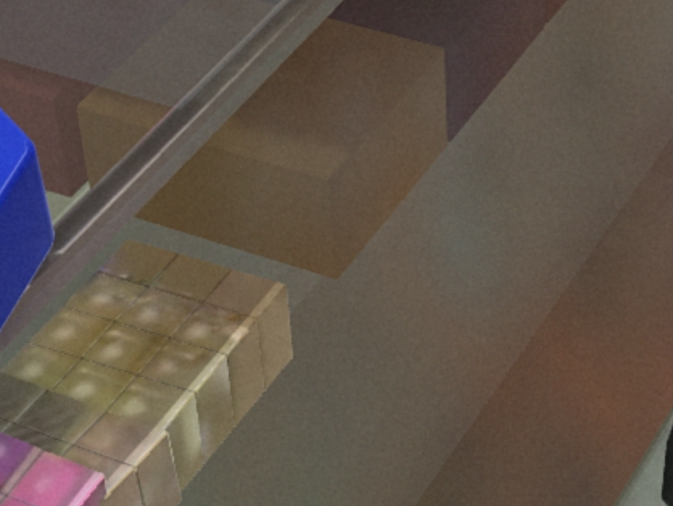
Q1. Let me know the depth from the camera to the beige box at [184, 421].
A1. approx. 35.5 in

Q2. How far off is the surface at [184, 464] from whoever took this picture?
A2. approx. 35.9 in

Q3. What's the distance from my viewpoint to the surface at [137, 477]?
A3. approx. 34.5 in

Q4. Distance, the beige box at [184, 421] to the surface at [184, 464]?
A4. approx. 0.9 in

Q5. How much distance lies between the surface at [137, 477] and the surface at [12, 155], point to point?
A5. approx. 7.5 in

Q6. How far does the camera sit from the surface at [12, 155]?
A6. approx. 28.9 in

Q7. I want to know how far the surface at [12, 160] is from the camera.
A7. approx. 28.9 in

